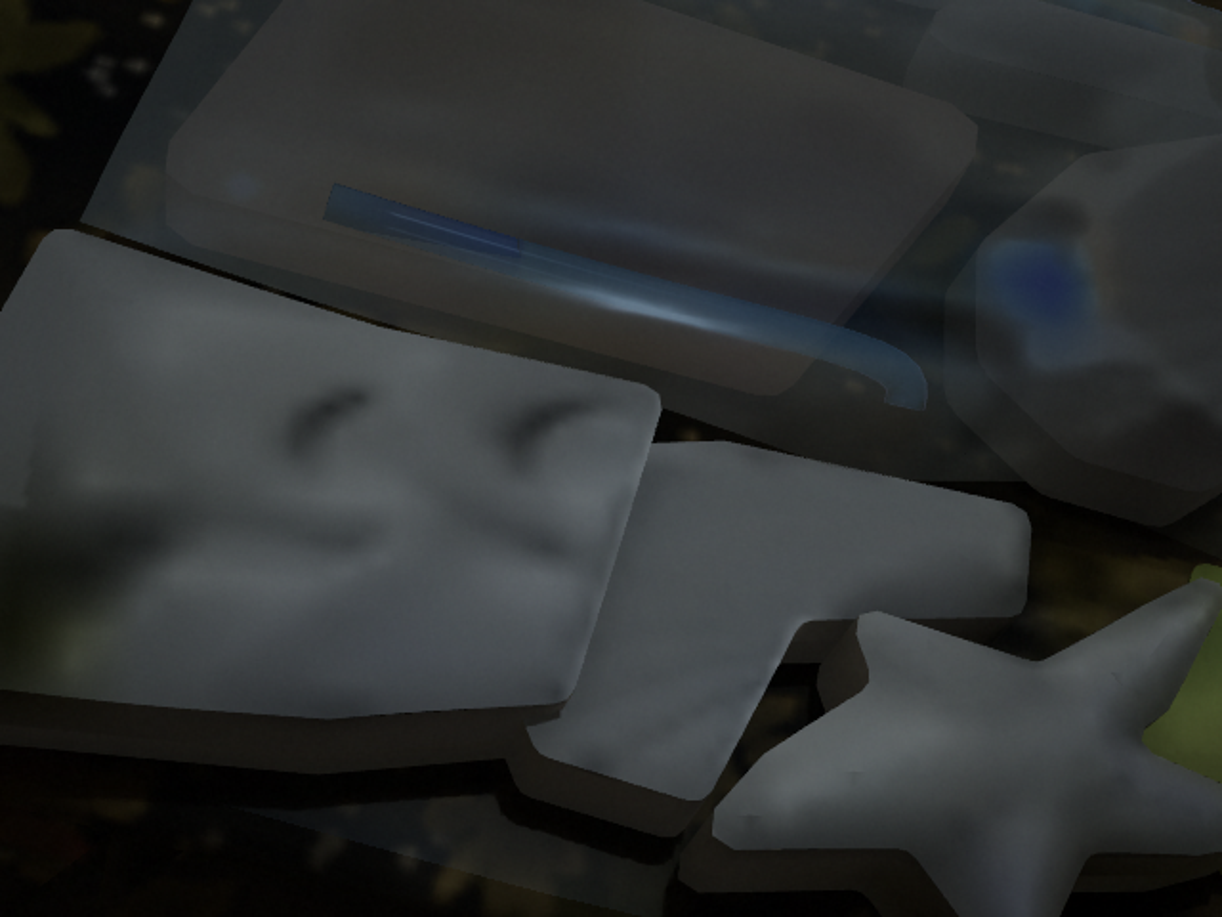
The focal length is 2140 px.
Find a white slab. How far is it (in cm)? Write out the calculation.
Pixel: (294, 554)
Edges: (220, 766), (343, 315)
Size in pixels = sqrt((343 - 220)^2 + (766 - 315)^2) = 467 px
Real size: about 6.4 cm
Distance = focal length * real size / size in pixels = 2140 * 6.4 / 467 = 29.3 cm
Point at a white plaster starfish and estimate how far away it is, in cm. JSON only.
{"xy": [984, 784], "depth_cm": 28.2}
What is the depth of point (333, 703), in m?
0.28
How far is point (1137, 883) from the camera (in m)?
0.30
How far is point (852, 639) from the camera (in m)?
0.30
